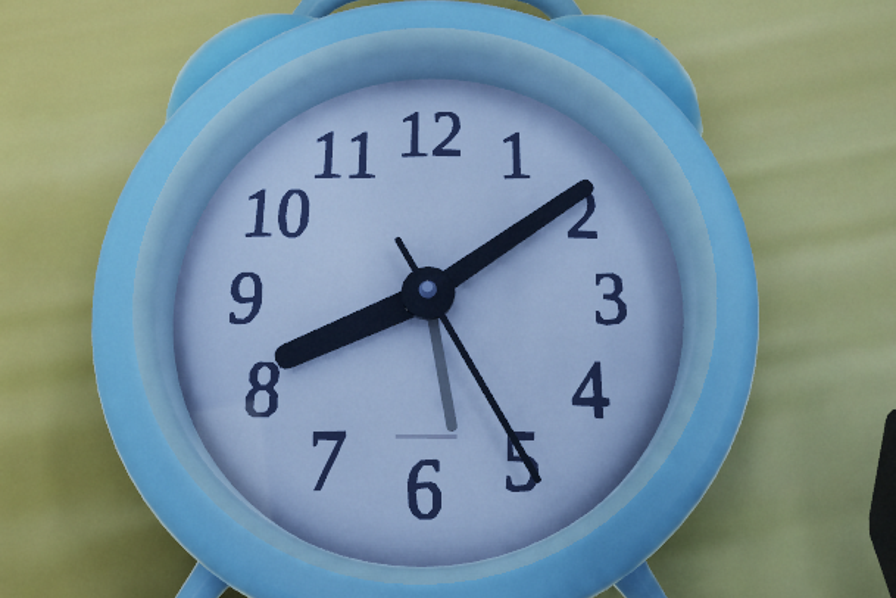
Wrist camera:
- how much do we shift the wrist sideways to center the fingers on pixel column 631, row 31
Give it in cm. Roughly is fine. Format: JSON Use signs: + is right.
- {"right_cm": 3}
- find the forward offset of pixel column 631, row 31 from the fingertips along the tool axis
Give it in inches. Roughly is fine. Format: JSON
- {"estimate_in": 3}
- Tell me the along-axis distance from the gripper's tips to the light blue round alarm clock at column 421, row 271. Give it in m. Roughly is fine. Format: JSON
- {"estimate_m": 0.04}
